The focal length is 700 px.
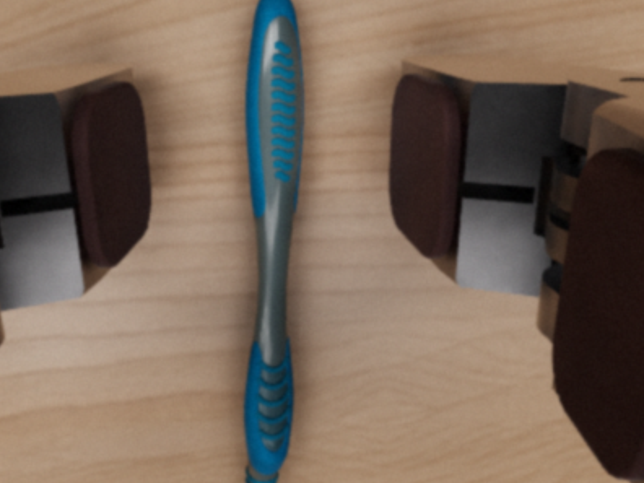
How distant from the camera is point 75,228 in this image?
109 millimetres

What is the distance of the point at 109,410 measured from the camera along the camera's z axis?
182mm

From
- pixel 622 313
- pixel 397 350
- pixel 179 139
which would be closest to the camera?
pixel 622 313

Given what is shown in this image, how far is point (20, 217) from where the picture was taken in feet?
0.34

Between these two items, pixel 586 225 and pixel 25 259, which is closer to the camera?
pixel 586 225

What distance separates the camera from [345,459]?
19.3 centimetres

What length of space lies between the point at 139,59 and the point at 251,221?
4.4 cm

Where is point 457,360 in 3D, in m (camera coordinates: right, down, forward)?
(0.035, 0.031, 0.185)

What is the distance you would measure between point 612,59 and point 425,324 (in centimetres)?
7.4

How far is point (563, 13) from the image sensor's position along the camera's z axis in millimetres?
158

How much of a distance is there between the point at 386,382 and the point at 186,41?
0.323 ft

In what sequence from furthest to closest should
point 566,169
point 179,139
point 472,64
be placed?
point 179,139 > point 472,64 > point 566,169

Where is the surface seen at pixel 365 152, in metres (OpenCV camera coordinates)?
(0.010, -0.020, 0.164)

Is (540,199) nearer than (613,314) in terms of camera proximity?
No

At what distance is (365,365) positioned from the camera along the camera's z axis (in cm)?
18.3

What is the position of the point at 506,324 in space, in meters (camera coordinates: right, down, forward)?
(0.047, 0.021, 0.183)

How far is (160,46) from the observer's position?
0.501 feet

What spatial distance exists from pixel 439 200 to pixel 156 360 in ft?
0.31

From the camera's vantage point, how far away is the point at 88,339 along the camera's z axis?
174mm

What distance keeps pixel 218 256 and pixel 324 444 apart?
6.2 centimetres

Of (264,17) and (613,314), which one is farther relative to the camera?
(264,17)

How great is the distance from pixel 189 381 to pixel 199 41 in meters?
0.09

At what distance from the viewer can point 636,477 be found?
0.07 metres
